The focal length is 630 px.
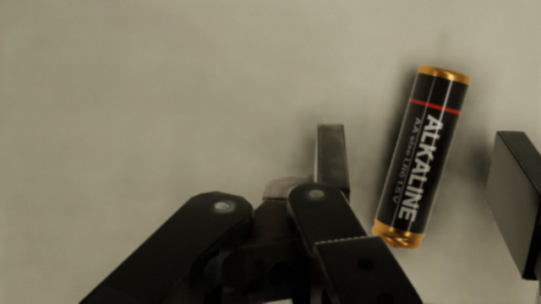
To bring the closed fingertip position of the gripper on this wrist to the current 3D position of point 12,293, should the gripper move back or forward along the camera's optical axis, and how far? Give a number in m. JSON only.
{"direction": "forward", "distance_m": 0.020}

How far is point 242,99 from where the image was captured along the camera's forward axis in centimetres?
18.1

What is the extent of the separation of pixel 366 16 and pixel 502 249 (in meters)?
0.08

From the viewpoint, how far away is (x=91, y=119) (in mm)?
184

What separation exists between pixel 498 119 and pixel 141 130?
10.2 cm

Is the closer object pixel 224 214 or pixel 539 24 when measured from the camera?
pixel 224 214

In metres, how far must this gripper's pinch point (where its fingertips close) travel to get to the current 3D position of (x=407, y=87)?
0.02

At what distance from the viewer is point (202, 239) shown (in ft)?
0.37

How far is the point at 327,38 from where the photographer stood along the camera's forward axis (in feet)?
0.58

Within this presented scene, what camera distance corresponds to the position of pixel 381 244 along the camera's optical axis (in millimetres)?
104

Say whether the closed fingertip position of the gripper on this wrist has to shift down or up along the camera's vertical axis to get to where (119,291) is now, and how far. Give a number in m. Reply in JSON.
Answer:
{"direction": "down", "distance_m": 0.020}

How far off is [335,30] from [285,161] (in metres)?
0.04

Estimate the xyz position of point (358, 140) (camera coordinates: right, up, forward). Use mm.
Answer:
(25, 3, 181)

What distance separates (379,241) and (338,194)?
0.077 ft

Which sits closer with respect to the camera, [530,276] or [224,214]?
[224,214]

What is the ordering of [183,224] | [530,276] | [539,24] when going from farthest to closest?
[539,24], [530,276], [183,224]

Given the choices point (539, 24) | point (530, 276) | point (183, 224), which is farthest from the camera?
point (539, 24)

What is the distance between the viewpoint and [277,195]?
138 mm

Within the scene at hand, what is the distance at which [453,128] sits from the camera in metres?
0.17

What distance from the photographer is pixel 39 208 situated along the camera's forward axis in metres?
0.19

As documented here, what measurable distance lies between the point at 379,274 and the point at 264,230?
0.03 m

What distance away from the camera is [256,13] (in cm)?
17.8

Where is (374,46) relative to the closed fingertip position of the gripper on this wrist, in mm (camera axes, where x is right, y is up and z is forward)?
(-10, 32, 5)

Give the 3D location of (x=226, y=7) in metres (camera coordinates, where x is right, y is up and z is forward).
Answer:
(-0.012, 0.041, 0.178)

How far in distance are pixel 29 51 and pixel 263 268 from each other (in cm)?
10.4

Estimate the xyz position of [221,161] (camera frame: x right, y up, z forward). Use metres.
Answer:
(-0.014, -0.003, 0.184)

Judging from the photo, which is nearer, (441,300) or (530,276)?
(530,276)
